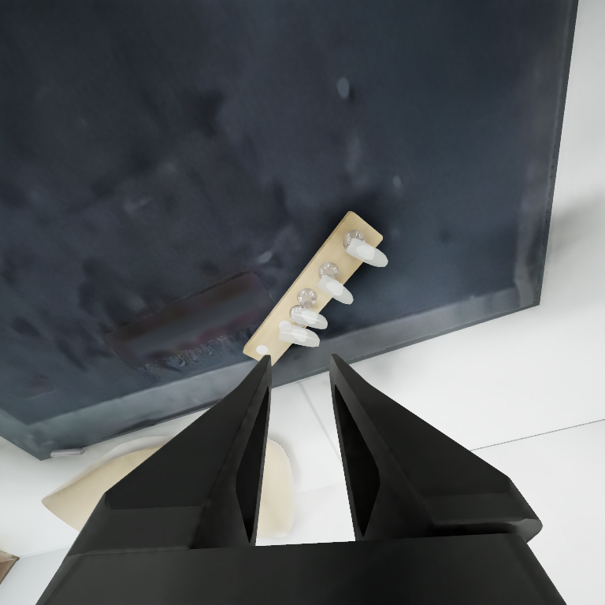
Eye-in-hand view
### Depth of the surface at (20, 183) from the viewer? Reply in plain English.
Approximately 0.115 m.

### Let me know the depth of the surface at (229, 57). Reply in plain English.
Approximately 0.097 m.

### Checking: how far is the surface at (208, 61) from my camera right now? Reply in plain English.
Somewhere near 0.097 m.

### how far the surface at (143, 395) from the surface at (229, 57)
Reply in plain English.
Somewhere around 0.223 m.

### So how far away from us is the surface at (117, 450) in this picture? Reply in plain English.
Maybe 0.202 m.

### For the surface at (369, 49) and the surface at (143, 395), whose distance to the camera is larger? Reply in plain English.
The surface at (143, 395) is the more distant one.

